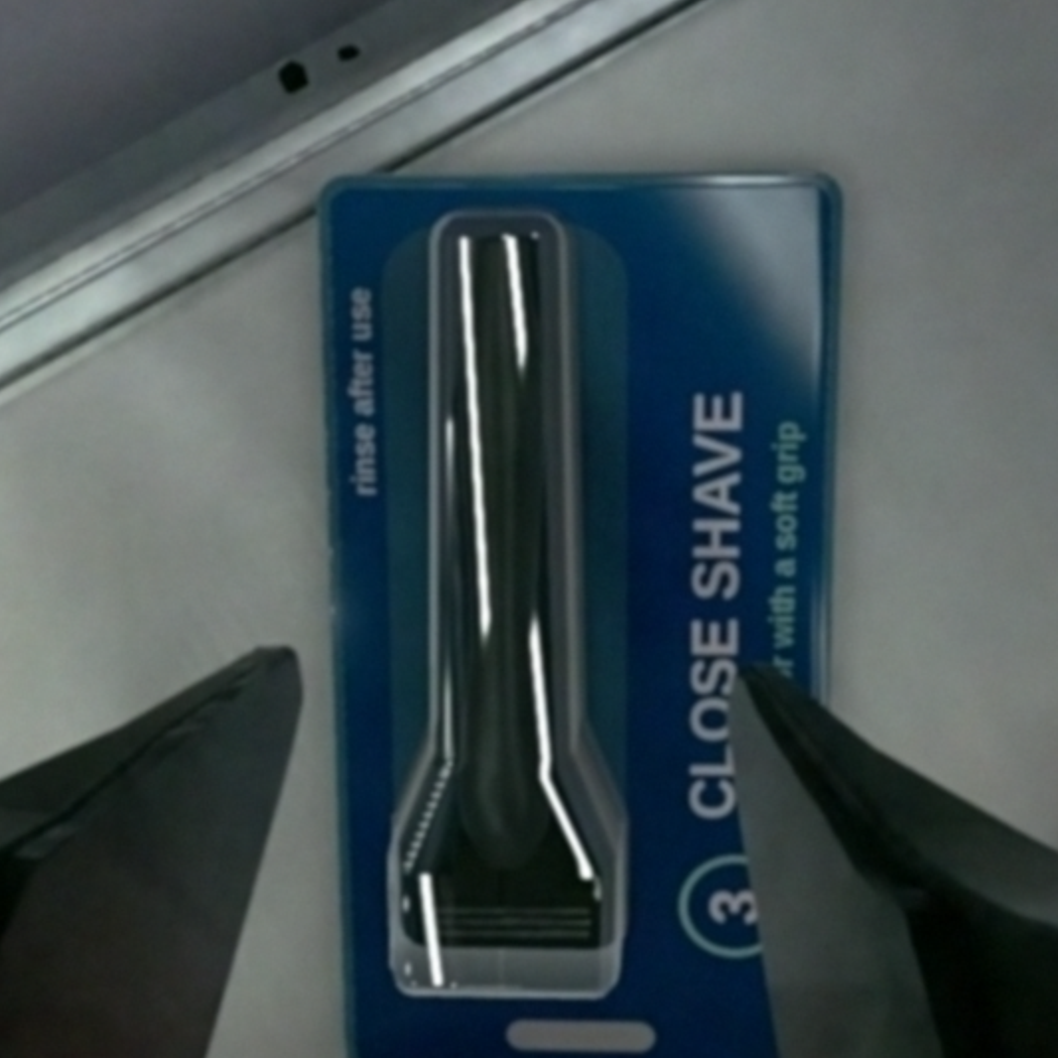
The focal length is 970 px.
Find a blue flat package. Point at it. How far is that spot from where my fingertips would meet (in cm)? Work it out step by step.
Where the fingertips would meet: pixel (512, 645), depth ≈ 14.2 cm
Blue flat package: pixel (612, 487), depth ≈ 20.0 cm
Forward = object depth − fingertip depth = 20.0 − 14.2 = 5.8 cm
Right of the fingertips ≈ 1.8 cm
Down from the fingertips ≈ -1.7 cm
Distance = √(forward² + right² + down²) = √(5.8² + 1.8² + (-1.7)²) = 6.3 cm
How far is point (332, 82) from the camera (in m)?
0.241
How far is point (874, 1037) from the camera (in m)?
0.081
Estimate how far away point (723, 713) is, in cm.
20.5
